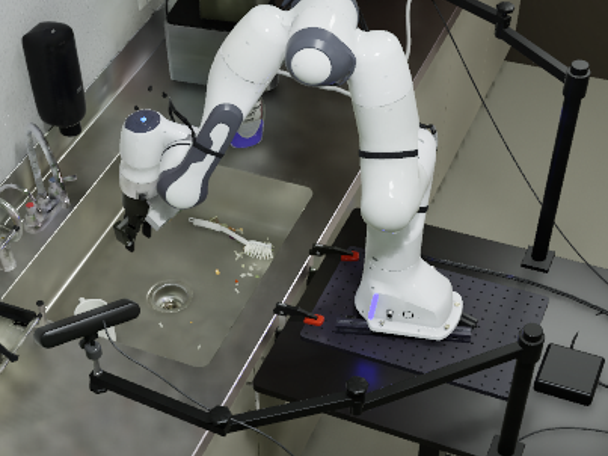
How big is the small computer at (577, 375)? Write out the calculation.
Actual size ~ 11.6 cm
Endpoints: (540, 365), (598, 382)
Size in the image = sqrt((598 - 540)**2 + (382 - 365)**2) = 60 px
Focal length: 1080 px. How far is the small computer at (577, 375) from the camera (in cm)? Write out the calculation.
Distance from the camera = focal length * actual size / size in the image = 1080 * 11.6 / 60 = 208.8 cm
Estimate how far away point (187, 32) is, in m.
2.850
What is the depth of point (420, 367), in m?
2.223
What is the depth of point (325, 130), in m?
2.802
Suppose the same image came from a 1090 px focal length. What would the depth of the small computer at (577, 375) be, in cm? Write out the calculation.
Distance from the camera = focal length * actual size / size in the image = 1090 * 11.6 / 60 = 210.7 cm
